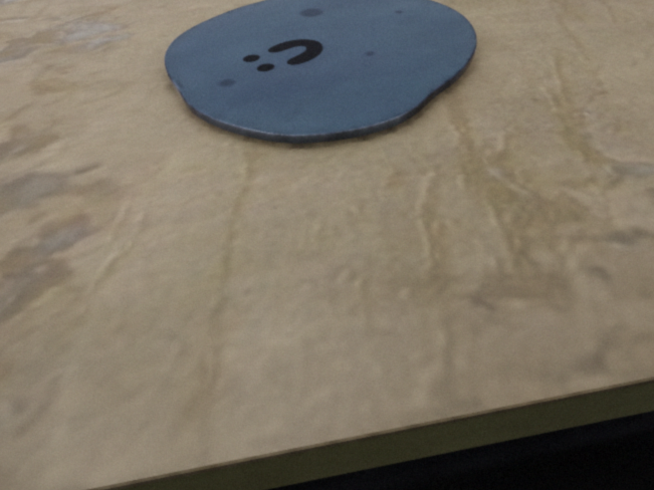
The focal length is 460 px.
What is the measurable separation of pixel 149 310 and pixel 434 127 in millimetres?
67

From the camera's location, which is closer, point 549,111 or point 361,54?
point 549,111

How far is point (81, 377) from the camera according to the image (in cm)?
6.1

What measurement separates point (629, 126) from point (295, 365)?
0.083 m

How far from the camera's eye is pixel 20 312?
70mm

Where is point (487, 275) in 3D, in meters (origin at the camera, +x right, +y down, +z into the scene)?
(0.024, 0.005, 0.069)

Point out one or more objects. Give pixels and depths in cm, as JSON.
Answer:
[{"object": "blue coaster", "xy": [323, 64], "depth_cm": 11.6}]

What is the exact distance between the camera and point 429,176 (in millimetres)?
86

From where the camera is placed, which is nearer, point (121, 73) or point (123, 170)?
point (123, 170)

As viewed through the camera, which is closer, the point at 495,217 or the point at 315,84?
the point at 495,217

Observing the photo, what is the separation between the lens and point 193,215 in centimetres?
8.3

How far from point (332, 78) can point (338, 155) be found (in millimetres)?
28

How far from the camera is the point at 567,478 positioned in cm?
5.9

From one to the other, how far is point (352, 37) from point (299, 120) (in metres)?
0.044

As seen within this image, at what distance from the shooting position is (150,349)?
0.063 m

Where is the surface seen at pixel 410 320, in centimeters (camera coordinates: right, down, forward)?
(1.2, 1.1, 6.4)

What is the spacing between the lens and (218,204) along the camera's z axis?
3.33 inches

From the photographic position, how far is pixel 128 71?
12.8cm
